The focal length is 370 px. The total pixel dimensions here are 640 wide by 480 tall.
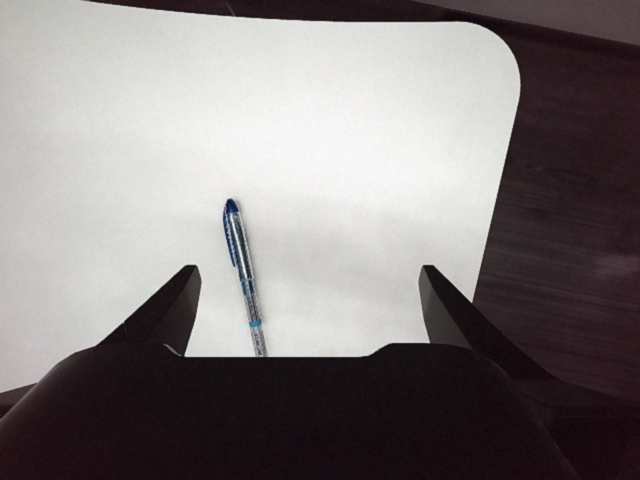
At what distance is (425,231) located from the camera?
0.288 metres

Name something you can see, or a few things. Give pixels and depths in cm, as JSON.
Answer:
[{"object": "pen cap", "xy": [236, 248], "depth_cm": 28.2}]

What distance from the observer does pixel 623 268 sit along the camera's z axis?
945 millimetres

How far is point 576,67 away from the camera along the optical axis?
0.881 meters

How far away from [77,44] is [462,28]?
0.931 feet

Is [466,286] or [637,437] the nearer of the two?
[637,437]

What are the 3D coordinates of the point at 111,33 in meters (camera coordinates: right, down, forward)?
(-0.155, -0.153, 0.274)

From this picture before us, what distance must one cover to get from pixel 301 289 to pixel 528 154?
85.0 centimetres

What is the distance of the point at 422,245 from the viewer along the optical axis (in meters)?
0.289

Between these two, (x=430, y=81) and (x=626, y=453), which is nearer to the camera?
(x=626, y=453)

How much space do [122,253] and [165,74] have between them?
0.471 ft

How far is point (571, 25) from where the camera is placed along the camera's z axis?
0.797m

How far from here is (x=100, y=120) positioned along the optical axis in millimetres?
284

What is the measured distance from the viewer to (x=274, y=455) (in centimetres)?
2.3

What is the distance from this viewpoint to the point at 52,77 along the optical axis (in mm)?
280

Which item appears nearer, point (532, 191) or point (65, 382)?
point (65, 382)

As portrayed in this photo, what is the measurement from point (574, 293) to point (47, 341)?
110.1cm

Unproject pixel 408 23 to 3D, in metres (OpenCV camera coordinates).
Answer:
(0.064, -0.156, 0.266)
